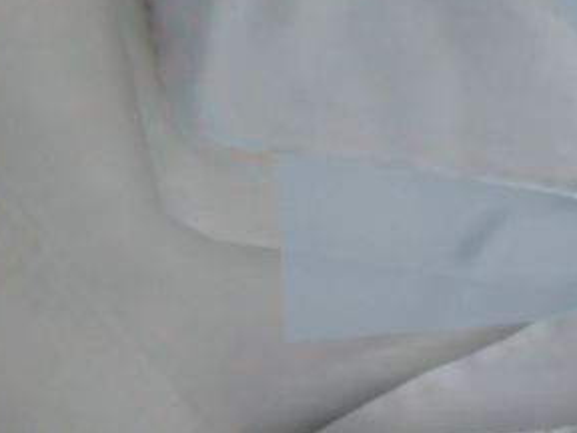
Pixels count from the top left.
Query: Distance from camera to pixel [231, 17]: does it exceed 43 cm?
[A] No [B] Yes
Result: A
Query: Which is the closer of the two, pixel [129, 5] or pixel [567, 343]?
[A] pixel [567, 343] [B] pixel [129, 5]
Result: B
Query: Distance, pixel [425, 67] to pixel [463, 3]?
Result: 1.4 cm
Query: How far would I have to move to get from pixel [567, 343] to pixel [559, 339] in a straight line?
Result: 0.2 cm
